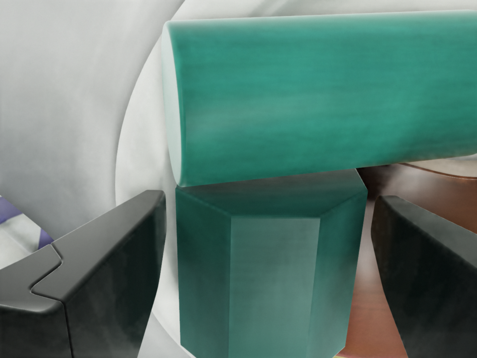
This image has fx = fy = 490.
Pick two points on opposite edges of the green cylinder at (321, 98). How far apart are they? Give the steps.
Actual span ~ 2.7 cm
Edge pixels: (318, 14), (324, 171)
Apparent span = sqrt((324 - 318)**2 + (171 - 14)**2) = 157 px
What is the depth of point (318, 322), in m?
0.099
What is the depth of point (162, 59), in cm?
9.5
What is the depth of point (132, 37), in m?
0.114
